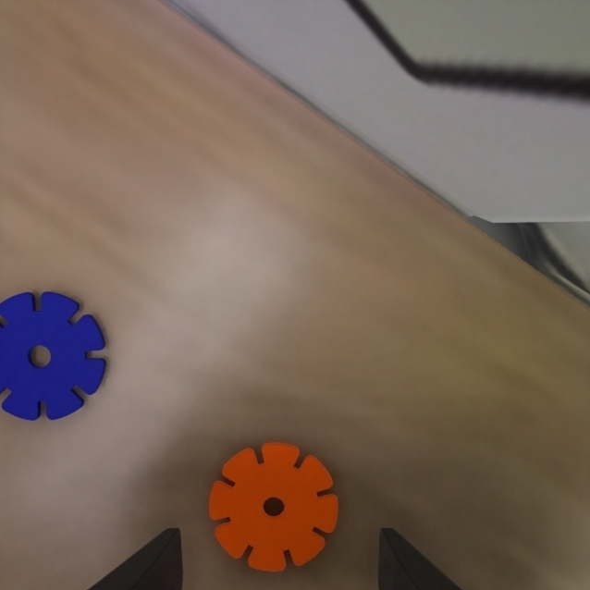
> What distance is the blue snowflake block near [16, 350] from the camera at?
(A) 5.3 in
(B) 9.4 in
A
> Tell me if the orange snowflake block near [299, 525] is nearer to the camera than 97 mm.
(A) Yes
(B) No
B
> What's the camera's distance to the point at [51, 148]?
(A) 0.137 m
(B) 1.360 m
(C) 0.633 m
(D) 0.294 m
A
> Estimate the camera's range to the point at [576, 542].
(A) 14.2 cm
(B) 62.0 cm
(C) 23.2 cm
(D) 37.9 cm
A
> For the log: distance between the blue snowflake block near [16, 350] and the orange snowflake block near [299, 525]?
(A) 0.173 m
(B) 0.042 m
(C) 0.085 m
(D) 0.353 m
C
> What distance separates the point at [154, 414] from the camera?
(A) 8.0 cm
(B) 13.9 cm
B
